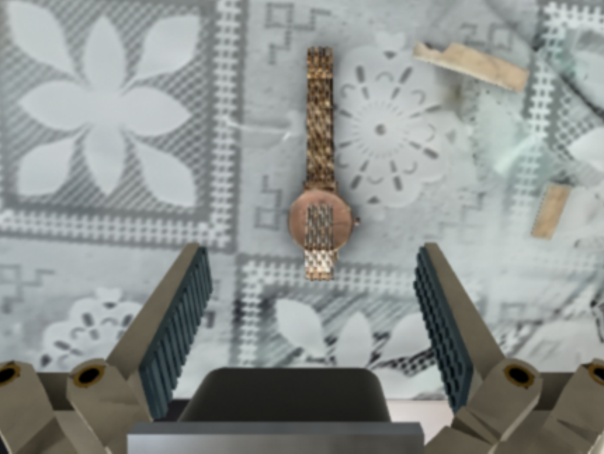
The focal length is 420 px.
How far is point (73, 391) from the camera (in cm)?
8.6
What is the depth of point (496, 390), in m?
0.087
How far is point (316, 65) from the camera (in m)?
0.198
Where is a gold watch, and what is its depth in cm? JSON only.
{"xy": [320, 222], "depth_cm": 18.9}
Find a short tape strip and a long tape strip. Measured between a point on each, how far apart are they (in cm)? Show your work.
Short tape strip: pixel (555, 200), depth: about 21.3 cm
Long tape strip: pixel (474, 65), depth: about 20.0 cm
Difference across the image: about 8.0 cm
Depth difference = 21.3 - 20.0 = 1.3 cm
Straight-line distance = sqrt(difference across the image^2 + depth difference^2) = sqrt(8.0^2 + 1.3^2) = 8.1 cm
